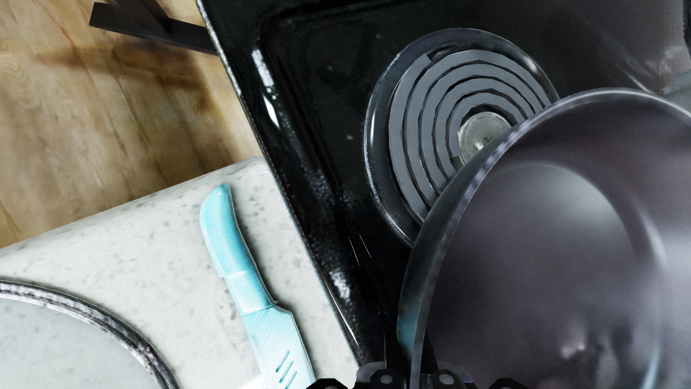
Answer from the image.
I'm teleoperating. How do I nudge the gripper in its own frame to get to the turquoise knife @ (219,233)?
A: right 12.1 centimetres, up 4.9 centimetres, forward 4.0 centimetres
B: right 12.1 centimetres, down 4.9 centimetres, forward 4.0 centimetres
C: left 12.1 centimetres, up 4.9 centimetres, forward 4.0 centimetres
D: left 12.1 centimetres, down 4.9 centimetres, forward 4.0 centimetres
C
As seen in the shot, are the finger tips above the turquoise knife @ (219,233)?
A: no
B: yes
A
